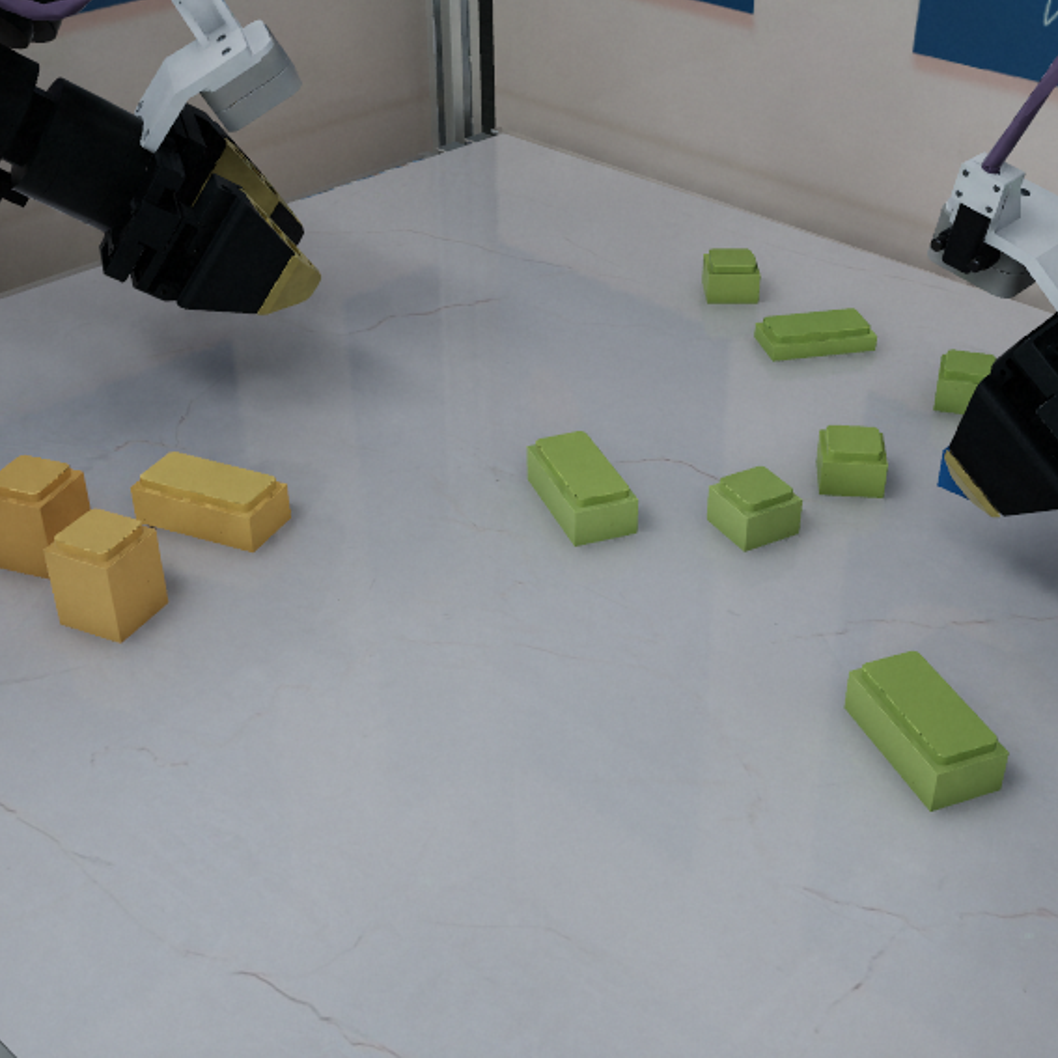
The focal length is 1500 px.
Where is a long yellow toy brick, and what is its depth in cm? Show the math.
Pixel: (170, 497)
Opposite edges: (136, 482), (287, 520)
Apparent size = sqrt((287 - 136)^2 + (520 - 482)^2) = 156 px
Real size ≈ 7.1 cm
Distance = focal length * real size / apparent size = 1500 * 7.1 / 156 = 68.3 cm
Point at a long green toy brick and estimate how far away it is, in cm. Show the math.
Pixel: (920, 739)
Opposite edges: (870, 662), (981, 796)
Apparent size = sqrt((981 - 870)^2 + (796 - 662)^2) = 174 px
Real size ≈ 6.6 cm
Distance = focal length * real size / apparent size = 1500 * 6.6 / 174 = 56.9 cm
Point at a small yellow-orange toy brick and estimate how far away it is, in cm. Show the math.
Pixel: (94, 599)
Opposite edges: (93, 509), (120, 643)
Apparent size = sqrt((120 - 93)^2 + (643 - 509)^2) = 137 px
Real size ≈ 5.7 cm
Distance = focal length * real size / apparent size = 1500 * 5.7 / 137 = 62.4 cm
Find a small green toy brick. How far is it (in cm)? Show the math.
Pixel: (849, 450)
Opposite edges: (815, 461), (887, 461)
Apparent size = 887 - 815 = 72 px
Real size ≈ 3.6 cm
Distance = focal length * real size / apparent size = 1500 * 3.6 / 72 = 75.0 cm
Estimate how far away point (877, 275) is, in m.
0.963
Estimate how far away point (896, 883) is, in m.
0.529
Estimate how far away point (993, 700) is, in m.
0.614
